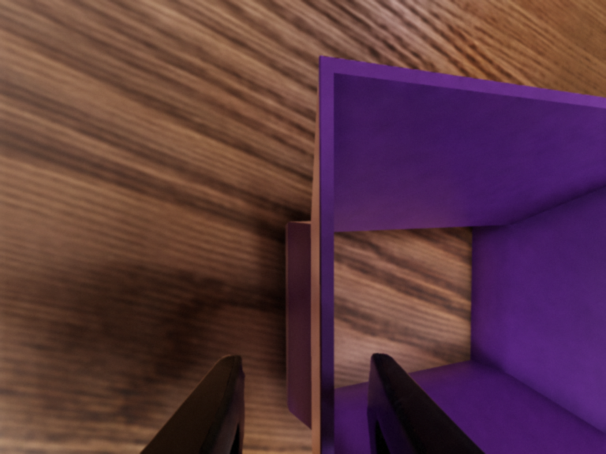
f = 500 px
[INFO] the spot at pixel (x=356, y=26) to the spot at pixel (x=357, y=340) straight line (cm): 10.3
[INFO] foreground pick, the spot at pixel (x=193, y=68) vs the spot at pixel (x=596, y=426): spot at pixel (x=193, y=68)
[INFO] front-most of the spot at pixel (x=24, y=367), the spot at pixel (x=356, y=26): spot at pixel (x=24, y=367)
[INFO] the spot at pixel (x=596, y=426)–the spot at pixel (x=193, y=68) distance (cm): 16.6
